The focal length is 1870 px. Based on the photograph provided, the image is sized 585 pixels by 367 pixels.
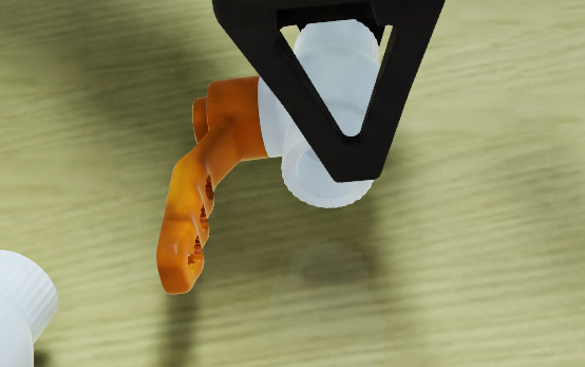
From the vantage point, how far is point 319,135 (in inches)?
22.38

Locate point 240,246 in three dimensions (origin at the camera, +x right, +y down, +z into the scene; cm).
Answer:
(-1.8, 2.1, 63.2)

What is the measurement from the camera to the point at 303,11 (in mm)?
541

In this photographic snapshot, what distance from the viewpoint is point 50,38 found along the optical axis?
73.3cm

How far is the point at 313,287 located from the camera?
61.6 cm

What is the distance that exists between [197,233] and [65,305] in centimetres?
6.5

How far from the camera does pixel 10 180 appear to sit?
660mm

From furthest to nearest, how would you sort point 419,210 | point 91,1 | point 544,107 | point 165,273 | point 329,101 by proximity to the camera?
1. point 91,1
2. point 544,107
3. point 419,210
4. point 329,101
5. point 165,273

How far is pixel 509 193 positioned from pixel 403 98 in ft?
0.37

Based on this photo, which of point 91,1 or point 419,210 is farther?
point 91,1

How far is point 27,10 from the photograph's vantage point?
750 mm

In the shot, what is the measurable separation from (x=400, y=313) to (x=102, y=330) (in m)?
0.10

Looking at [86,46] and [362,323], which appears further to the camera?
[86,46]

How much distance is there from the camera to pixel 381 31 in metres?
0.64

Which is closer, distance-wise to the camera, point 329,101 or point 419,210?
point 329,101

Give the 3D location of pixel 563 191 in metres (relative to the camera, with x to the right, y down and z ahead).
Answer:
(0.096, 0.003, 0.659)

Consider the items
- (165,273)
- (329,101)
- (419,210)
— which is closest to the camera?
(165,273)

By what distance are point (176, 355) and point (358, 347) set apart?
58mm

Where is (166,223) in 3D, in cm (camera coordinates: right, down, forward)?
(-3.8, 1.2, 55.8)

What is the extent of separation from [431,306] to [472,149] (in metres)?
0.09

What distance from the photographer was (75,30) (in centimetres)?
73.9

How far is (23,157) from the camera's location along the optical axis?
671mm

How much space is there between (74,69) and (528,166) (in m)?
0.18
